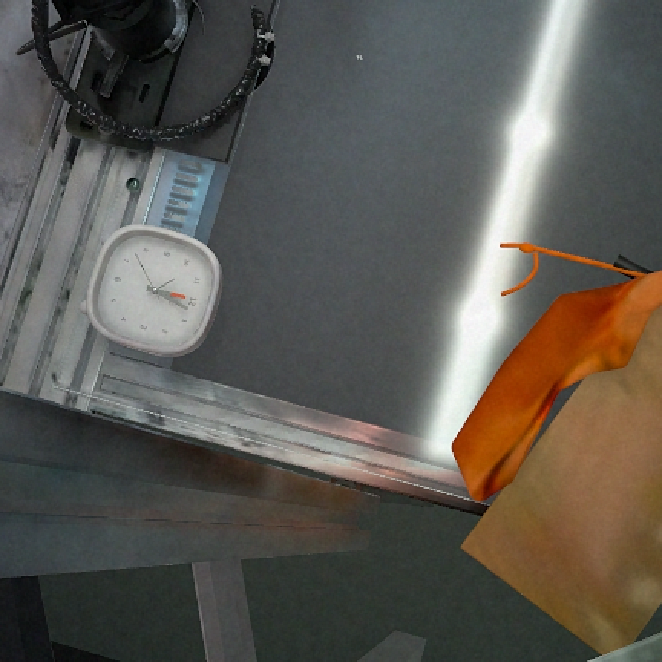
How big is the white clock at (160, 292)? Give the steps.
Real size: about 9.3 cm
Opposite edges: (93, 270), (215, 310)
Size in the image = sqrt((215 - 93)^2 + (310 - 270)^2) = 128 px
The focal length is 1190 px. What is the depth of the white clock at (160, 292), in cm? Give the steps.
Depth = focal length * real size / size in the image = 1190 * 9.3 / 128 = 86.5 cm
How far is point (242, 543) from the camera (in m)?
0.472
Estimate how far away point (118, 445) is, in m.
0.307
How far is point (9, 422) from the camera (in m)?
0.242
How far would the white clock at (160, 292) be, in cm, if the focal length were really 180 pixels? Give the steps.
Depth = focal length * real size / size in the image = 180 * 9.3 / 128 = 13.1 cm
